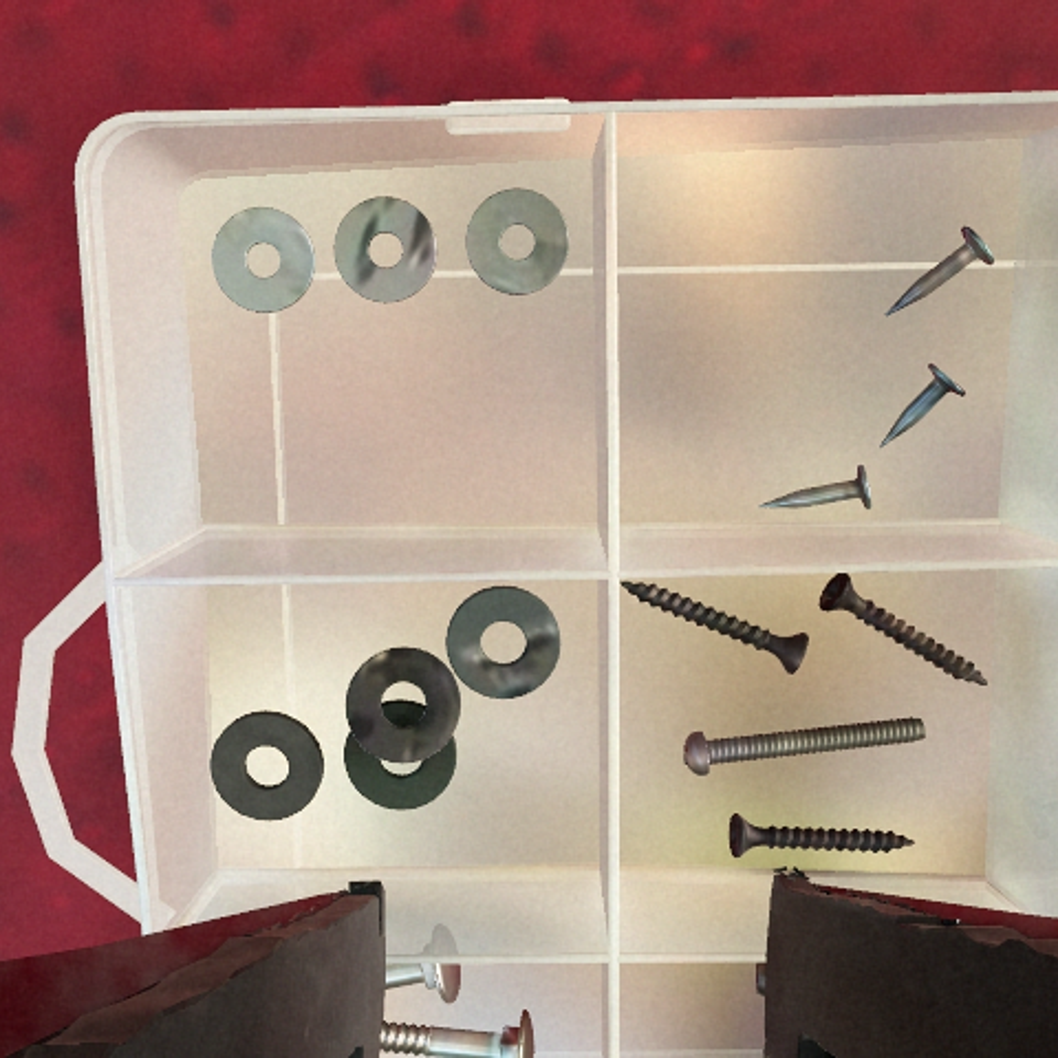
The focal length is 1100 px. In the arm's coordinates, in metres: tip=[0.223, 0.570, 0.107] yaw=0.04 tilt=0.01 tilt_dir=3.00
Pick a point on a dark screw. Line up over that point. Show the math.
Dark screw: pixel (865, 609)
Where the gripper would land: (554, 694)
Offset right in the picture ≈ 0.044 m
Offset up in the picture ≈ 0.013 m
Picture right, in the arm's axes = (cos(yaw), sin(yaw)) = (cos(0.04), sin(0.04)) = (0.999, 0.040)
Picture up, in the arm's axes = (-sin(yaw), cos(yaw)) = (-0.040, 0.999)
Move = offset right × picture right + offset up × picture up = 0.044 × (0.999, 0.040) + 0.013 × (-0.040, 0.999) = (0.043, 0.015) m
Target = tip + move = (0.223, 0.570) + (0.043, 0.015) = (0.266, 0.585) m
Length of the move = √(0.043² + 0.015²) = 0.046 m
Lined up already (within 0.02 m)? 0.046 ≥ 0.02, so no
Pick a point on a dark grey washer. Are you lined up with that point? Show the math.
Dark grey washer: pixel (534, 655)
Where the gripper would land: (554, 694)
Offset right in the picture ≈ -0.003 m
Offset up in the picture ≈ 0.006 m
Picture right, in the arm's axes = (cos(yaw), sin(yaw)) = (cos(0.04), sin(0.04)) = (0.999, 0.040)
Picture up, in the arm's axes = (-sin(yaw), cos(yaw)) = (-0.040, 0.999)
Move = offset right × picture right + offset up × picture up = -0.003 × (0.999, 0.040) + 0.006 × (-0.040, 0.999) = (-0.003, 0.006) m
Target = tip + move = (0.223, 0.570) + (-0.003, 0.006) = (0.220, 0.576) m
Length of the move = √((-0.003)² + 0.006²) = 0.007 m
Lined up (within 0.02 m)? 0.007 < 0.02, so yes
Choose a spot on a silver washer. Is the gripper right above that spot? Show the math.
Silver washer: pixel (230, 261)
Where the gripper would land: (554, 694)
Offset right in the picture ≈ -0.045 m
Offset up in the picture ≈ 0.061 m
Picture right, in the arm's axes = (cos(yaw), sin(yaw)) = (cos(0.04), sin(0.04)) = (0.999, 0.040)
Picture up, in the arm's axes = (-sin(yaw), cos(yaw)) = (-0.040, 0.999)
Move = offset right × picture right + offset up × picture up = -0.045 × (0.999, 0.040) + 0.061 × (-0.040, 0.999) = (-0.047, 0.059) m
Target = tip + move = (0.223, 0.570) + (-0.047, 0.059) = (0.176, 0.629) m
Length of the move = √((-0.047)² + 0.059²) = 0.075 m
Lined up (within 0.02 m)? 0.075 ≥ 0.02, so no
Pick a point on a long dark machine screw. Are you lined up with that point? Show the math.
Long dark machine screw: pixel (849, 737)
Where the gripper would land: (554, 694)
Offset right in the picture ≈ 0.042 m
Offset up in the picture ≈ -0.006 m
Picture right, in the arm's axes = (cos(yaw), sin(yaw)) = (cos(0.04), sin(0.04)) = (0.999, 0.040)
Picture up, in the arm's axes = (-sin(yaw), cos(yaw)) = (-0.040, 0.999)
Move = offset right × picture right + offset up × picture up = 0.042 × (0.999, 0.040) + (-0.006) × (-0.040, 0.999) = (0.042, -0.004) m
Target = tip + move = (0.223, 0.570) + (0.042, -0.004) = (0.265, 0.566) m
Length of the move = √(0.042² + (-0.004)²) = 0.042 m
Lined up (within 0.02 m)? 0.042 ≥ 0.02, so no
